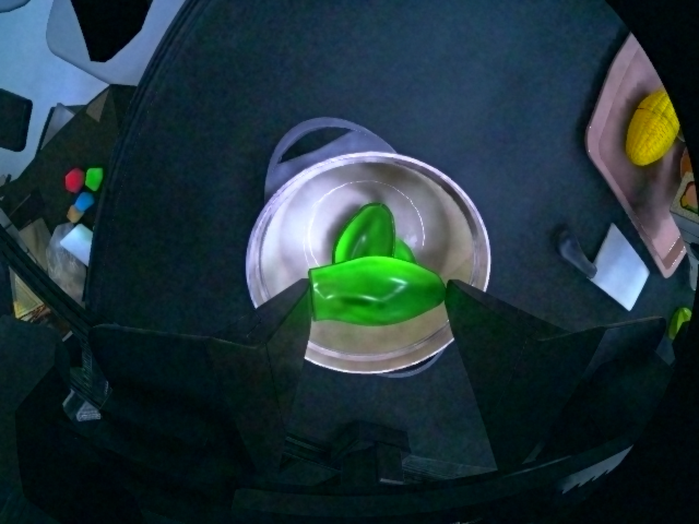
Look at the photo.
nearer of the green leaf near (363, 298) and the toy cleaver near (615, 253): the green leaf
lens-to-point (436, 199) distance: 16.8 cm
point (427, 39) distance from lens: 13.8 cm
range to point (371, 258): 10.6 cm
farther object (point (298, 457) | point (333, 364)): point (298, 457)
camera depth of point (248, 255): 12.9 cm
